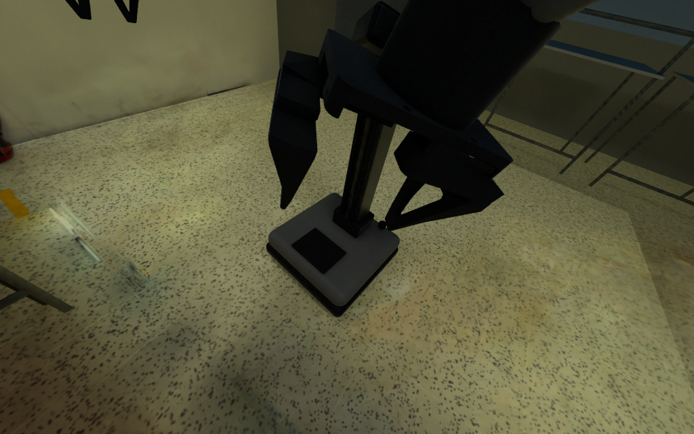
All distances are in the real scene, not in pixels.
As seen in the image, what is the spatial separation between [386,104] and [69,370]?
4.330 feet

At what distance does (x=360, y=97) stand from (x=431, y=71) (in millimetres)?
31

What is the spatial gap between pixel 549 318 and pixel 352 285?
1.08 meters

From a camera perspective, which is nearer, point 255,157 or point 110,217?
point 110,217

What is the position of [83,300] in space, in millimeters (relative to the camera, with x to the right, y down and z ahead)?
(-1060, 336, 949)

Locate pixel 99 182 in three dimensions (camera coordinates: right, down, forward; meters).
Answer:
(-1.430, -0.198, 1.368)

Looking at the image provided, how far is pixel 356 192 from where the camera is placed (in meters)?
0.97

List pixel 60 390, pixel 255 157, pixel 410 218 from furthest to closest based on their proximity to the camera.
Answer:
1. pixel 255 157
2. pixel 60 390
3. pixel 410 218

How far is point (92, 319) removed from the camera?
35.85 inches

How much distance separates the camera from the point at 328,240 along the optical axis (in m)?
1.08

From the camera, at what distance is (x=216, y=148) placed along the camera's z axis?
1.75 m

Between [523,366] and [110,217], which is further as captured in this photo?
[110,217]

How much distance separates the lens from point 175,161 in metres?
1.59

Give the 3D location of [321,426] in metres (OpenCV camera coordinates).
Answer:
(-0.086, 0.713, 0.803)

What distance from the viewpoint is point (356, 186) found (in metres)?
0.95

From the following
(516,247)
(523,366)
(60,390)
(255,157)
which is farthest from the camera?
(255,157)

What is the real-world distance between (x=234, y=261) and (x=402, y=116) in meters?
1.24

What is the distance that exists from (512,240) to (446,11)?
1843mm

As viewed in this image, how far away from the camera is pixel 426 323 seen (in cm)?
110.1

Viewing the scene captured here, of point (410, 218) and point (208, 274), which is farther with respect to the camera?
point (208, 274)

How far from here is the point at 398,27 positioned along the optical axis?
0.10 m

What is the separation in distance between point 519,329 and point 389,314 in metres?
0.65

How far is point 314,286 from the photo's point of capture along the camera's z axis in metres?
1.02
